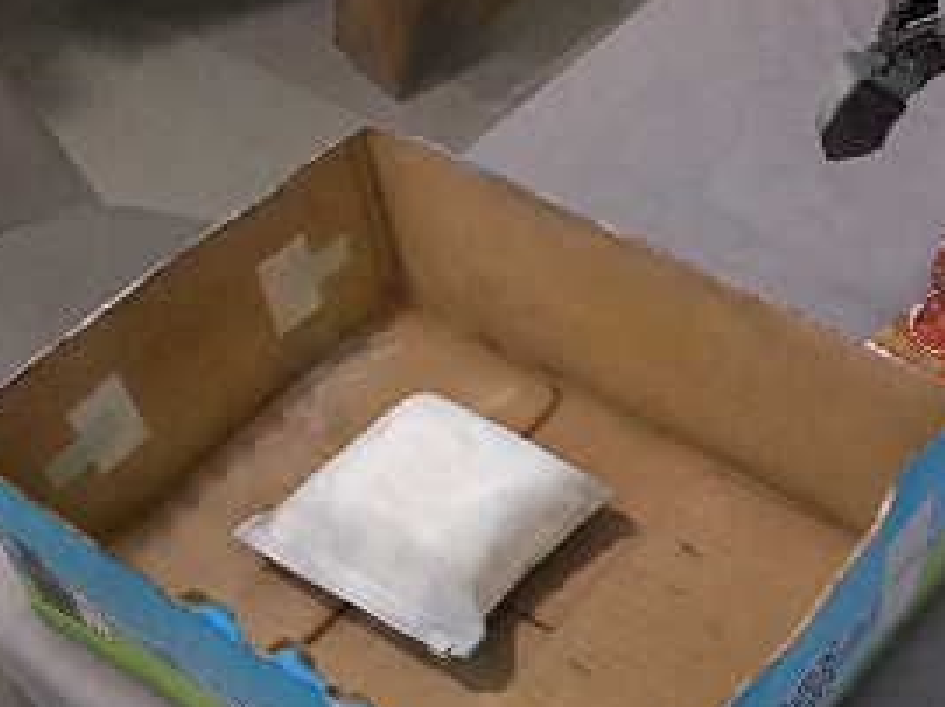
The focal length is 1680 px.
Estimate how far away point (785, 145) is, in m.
0.961
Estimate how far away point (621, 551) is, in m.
0.774
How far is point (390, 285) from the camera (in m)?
0.889
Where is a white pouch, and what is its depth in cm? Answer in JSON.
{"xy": [498, 498], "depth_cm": 73.3}
